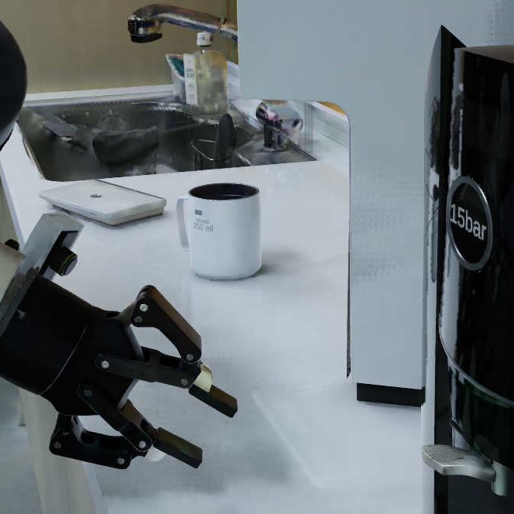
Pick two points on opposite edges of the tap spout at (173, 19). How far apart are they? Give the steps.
Actual span ≈ 15.2 cm
Endpoints: (127, 26), (212, 15)
Span in the image = √((212 - 127)² + (26 - 15)²) = 86 px
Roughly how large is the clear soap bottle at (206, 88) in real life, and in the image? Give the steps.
Actual span ≈ 13.6 cm
Endpoints: (204, 50), (208, 115)
Span in the image = √((208 - 204)² + (115 - 50)²) = 65 px
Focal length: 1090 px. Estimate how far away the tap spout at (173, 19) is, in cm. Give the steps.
Distance = focal length · actual span / span in the image = 1090 · 15.2 / 86 = 192.7 cm
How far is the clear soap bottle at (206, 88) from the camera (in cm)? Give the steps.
Distance = focal length · actual span / span in the image = 1090 · 13.6 / 65 = 228.1 cm
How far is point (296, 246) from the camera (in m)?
1.37
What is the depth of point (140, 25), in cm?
188.7
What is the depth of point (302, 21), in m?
0.83
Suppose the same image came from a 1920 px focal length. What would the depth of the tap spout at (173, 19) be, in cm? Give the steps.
Distance = focal length · actual span / span in the image = 1920 · 15.2 / 86 = 339.3 cm
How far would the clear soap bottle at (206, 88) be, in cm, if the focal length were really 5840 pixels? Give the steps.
Distance = focal length · actual span / span in the image = 5840 · 13.6 / 65 = 1221.9 cm
